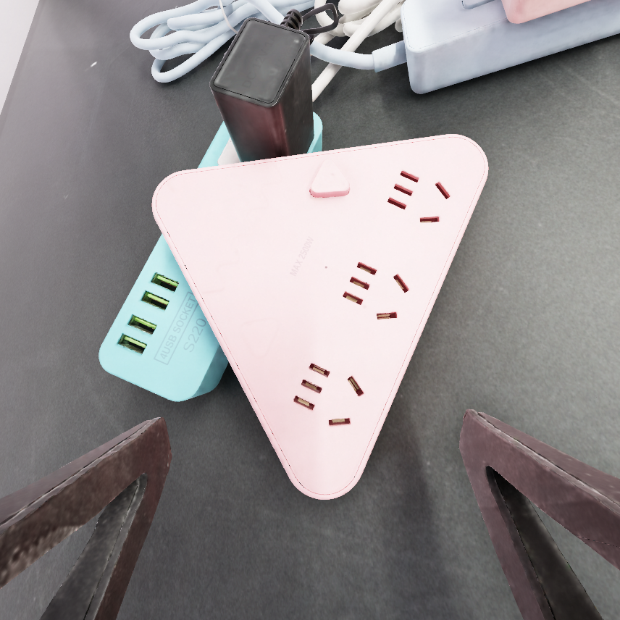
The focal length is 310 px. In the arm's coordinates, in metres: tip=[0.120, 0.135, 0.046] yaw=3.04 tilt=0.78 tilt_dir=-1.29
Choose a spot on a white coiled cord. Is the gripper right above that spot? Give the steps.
White coiled cord: pixel (361, 32)
Spot straight below the gripper: (333, 430)
Offset right in the image ≈ 0.023 m
Offset up in the image ≈ 0.221 m
Image right, in the arm's axes = (cos(yaw), sin(yaw)) = (cos(3.04), sin(3.04)) = (-0.995, 0.101)
Image up, in the arm's axes = (-sin(yaw), cos(yaw)) = (-0.101, -0.995)
Move = offset right * image right + offset up * image up = 0.023 * (-0.995, 0.101) + 0.221 * (-0.101, -0.995) = (-0.045, -0.218) m
Goal = tip + move = (0.120, 0.135) + (-0.045, -0.218) = (0.075, -0.083) m
Distance to move = sqrt((-0.045)^2 + (-0.218)^2) = 0.223 m
Lined up (within 0.02 m)? 0.223 >= 0.02, so no
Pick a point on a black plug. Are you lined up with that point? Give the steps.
Black plug: pixel (274, 84)
Spot straight below the gripper: (333, 430)
Offset right in the image ≈ -0.003 m
Offset up in the image ≈ 0.113 m
Image right, in the arm's axes = (cos(yaw), sin(yaw)) = (cos(3.04), sin(3.04)) = (-0.995, 0.101)
Image up, in the arm's axes = (-sin(yaw), cos(yaw)) = (-0.101, -0.995)
Move = offset right * image right + offset up * image up = -0.003 * (-0.995, 0.101) + 0.113 * (-0.101, -0.995) = (-0.008, -0.113) m
Goal = tip + move = (0.120, 0.135) + (-0.008, -0.113) = (0.112, 0.022) m
Distance to move = sqrt((-0.008)^2 + (-0.113)^2) = 0.113 m
Lined up (within 0.02 m)? 0.113 >= 0.02, so no
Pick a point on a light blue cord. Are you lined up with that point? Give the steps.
Light blue cord: pixel (356, 62)
Spot straight below the gripper: (333, 430)
Offset right in the image ≈ 0.018 m
Offset up in the image ≈ 0.198 m
Image right, in the arm's axes = (cos(yaw), sin(yaw)) = (cos(3.04), sin(3.04)) = (-0.995, 0.101)
Image up, in the arm's axes = (-sin(yaw), cos(yaw)) = (-0.101, -0.995)
Move = offset right * image right + offset up * image up = 0.018 * (-0.995, 0.101) + 0.198 * (-0.101, -0.995) = (-0.038, -0.195) m
Goal = tip + move = (0.120, 0.135) + (-0.038, -0.195) = (0.082, -0.060) m
Distance to move = sqrt((-0.038)^2 + (-0.195)^2) = 0.199 m
Lined up (within 0.02 m)? 0.199 >= 0.02, so no
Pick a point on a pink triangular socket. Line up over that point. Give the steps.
Pink triangular socket: pixel (330, 316)
Spot straight below the gripper: (333, 430)
Offset right in the image ≈ 0.003 m
Offset up in the image ≈ 0.040 m
Image right, in the arm's axes = (cos(yaw), sin(yaw)) = (cos(3.04), sin(3.04)) = (-0.995, 0.101)
Image up, in the arm's axes = (-sin(yaw), cos(yaw)) = (-0.101, -0.995)
Move = offset right * image right + offset up * image up = 0.003 * (-0.995, 0.101) + 0.040 * (-0.101, -0.995) = (-0.007, -0.039) m
Goal = tip + move = (0.120, 0.135) + (-0.007, -0.039) = (0.113, 0.096) m
Distance to move = sqrt((-0.007)^2 + (-0.039)^2) = 0.040 m
Lined up already (within 0.02 m)? 0.040 >= 0.02, so no
